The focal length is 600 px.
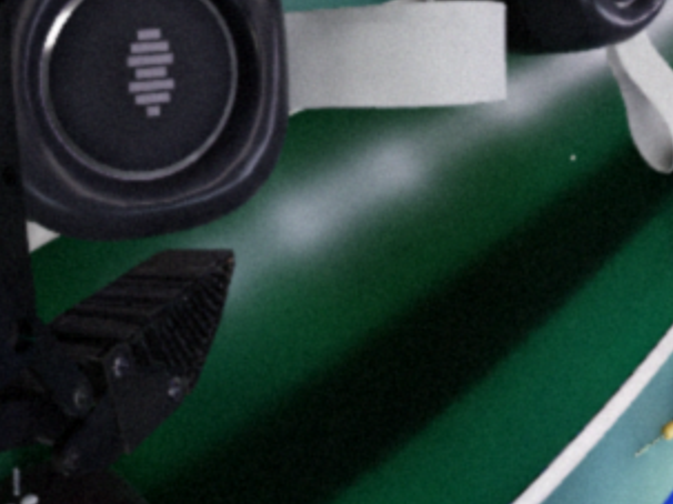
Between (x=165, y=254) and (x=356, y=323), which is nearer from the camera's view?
(x=165, y=254)

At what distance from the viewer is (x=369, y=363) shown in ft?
1.40

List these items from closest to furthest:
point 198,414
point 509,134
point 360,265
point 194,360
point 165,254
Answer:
point 194,360 → point 165,254 → point 198,414 → point 360,265 → point 509,134

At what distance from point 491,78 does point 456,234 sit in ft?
0.83

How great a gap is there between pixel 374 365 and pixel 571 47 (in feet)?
0.84

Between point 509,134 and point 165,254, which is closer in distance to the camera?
point 165,254

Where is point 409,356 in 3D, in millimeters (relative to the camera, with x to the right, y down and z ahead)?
(53, 79, 446)

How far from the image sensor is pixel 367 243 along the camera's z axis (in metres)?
0.40

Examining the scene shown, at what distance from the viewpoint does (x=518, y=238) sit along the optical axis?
0.48 meters

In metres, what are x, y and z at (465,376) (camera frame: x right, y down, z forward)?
(0.103, 0.104, 0.483)

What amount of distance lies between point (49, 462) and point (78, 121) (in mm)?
209

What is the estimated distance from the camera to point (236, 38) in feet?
0.62

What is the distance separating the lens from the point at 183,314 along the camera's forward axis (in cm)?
15.3

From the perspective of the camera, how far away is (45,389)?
10.4cm

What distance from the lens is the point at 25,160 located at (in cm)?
15.7

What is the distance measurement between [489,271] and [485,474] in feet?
0.67

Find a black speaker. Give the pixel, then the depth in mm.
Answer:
(121, 38), 167 mm

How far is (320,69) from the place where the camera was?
0.684ft
